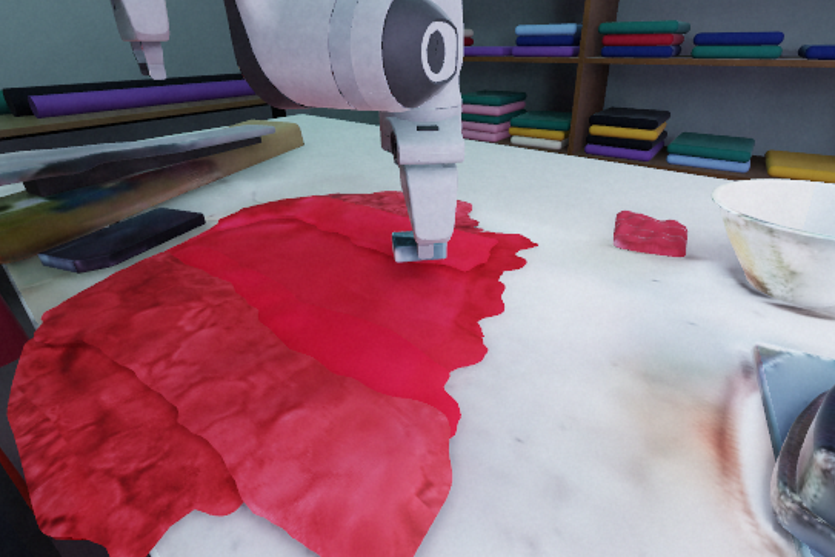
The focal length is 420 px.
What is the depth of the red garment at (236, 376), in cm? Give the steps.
Real size ≈ 38.5 cm
Edge pixels: (15, 372), (447, 381)
Apparent size = √((447 - 15)² + (381 - 372)²) = 432 px
Distance = focal length · real size / apparent size = 420 · 38.5 / 432 = 37.4 cm
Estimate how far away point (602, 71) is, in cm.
207.8
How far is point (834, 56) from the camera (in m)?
1.407
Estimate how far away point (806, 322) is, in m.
0.438
